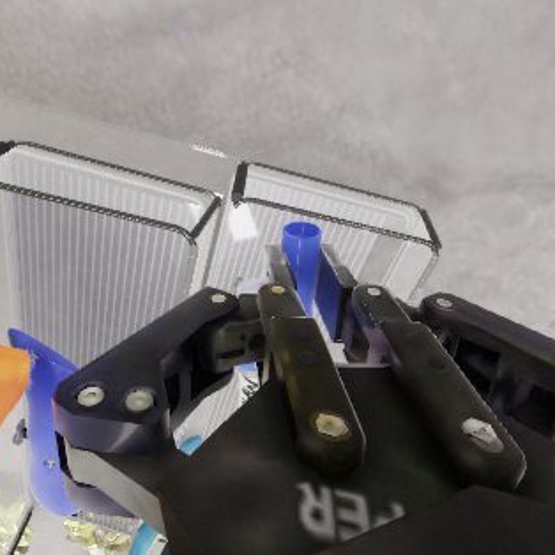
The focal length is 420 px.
| the spot at <320, 301> camera depth | 0.164 m |
| 3D dist the spot at <241, 372> to the spot at <144, 433> | 0.129 m |
| nearer the camera, the spot at <29, 416> or the spot at <144, 433> | the spot at <144, 433> |
| 3D dist the spot at <320, 301> to the spot at <29, 416> | 0.147 m |
| farther target (the spot at <241, 372>, the spot at <182, 455>) | the spot at <241, 372> |
| camera depth of the spot at <48, 64> | 0.148 m |
| estimated depth of the spot at <536, 221> | 0.177 m |
